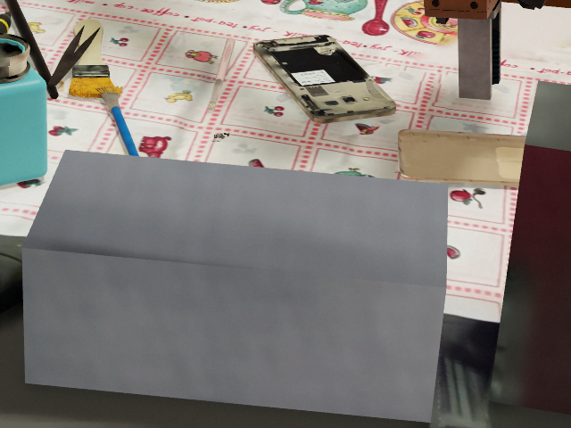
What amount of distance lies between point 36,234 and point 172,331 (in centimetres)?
9.4

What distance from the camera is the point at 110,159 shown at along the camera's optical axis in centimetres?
105.6

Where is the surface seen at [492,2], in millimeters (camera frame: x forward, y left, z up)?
(1181, -141, 145)

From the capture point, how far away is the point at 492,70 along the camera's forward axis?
128.1 centimetres

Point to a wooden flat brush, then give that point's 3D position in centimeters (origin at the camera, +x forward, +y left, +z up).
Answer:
[83,74], at (135.5, 15.8, 10.9)

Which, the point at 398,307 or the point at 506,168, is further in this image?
the point at 506,168

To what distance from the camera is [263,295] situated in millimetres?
961

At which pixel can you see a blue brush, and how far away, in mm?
[112, 101], 1316 mm

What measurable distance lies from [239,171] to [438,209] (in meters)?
0.124

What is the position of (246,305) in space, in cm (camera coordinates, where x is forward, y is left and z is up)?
(96.5, 2.2, -5.1)

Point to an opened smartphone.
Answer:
(319, 69)

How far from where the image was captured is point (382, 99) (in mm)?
1345

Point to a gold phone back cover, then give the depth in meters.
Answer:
(480, 156), 1.284 meters

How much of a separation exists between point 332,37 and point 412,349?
0.525 m

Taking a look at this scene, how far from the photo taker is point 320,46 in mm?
1432

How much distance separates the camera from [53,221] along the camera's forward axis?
38.84 inches

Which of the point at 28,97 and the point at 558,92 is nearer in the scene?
the point at 558,92

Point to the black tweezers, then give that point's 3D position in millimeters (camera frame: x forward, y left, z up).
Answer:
(63, 69), at (1355, 174, 113)

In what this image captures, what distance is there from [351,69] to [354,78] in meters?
0.015

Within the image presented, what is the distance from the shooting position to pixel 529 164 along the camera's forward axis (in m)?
0.936

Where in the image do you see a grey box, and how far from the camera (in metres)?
(327, 267), 0.959 metres

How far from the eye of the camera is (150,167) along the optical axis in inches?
41.33

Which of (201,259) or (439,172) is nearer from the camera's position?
(201,259)
